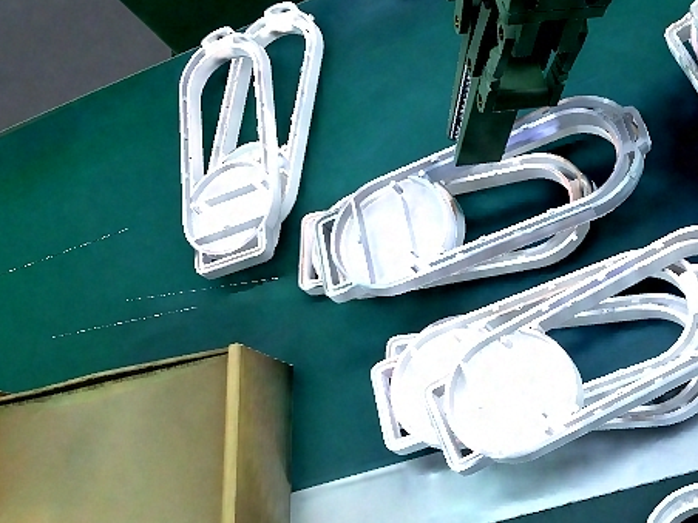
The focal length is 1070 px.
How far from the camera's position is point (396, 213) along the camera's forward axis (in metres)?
0.546

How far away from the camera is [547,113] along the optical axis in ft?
1.705

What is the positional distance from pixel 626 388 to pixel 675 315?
0.054 m

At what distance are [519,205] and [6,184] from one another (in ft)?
1.305

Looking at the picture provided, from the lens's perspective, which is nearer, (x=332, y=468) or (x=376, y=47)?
(x=332, y=468)

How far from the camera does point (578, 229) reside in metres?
0.544

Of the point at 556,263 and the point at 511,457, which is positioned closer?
the point at 511,457

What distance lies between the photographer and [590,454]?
513mm

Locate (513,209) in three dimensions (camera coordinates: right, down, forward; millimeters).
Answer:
(90, -29, 583)

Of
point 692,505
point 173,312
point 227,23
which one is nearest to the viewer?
point 692,505

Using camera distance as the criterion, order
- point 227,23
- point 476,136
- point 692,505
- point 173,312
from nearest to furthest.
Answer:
point 692,505 < point 476,136 < point 173,312 < point 227,23

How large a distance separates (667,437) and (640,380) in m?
0.046

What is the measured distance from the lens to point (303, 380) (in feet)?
1.972

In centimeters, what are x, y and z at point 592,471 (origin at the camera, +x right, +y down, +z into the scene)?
(11.6, 10.0, 50.9)

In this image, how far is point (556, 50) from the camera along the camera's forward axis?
410 millimetres

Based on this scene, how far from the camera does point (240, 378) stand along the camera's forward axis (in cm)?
55.1

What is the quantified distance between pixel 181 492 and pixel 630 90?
32.0 cm

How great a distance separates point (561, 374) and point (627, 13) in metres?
0.226

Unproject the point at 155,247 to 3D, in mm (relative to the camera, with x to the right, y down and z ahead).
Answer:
(-125, -9, 692)

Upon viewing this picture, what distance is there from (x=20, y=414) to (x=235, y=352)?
0.150m

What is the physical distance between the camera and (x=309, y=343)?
1.997 feet

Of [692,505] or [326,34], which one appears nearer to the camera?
[692,505]

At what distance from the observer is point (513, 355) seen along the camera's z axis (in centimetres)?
50.3
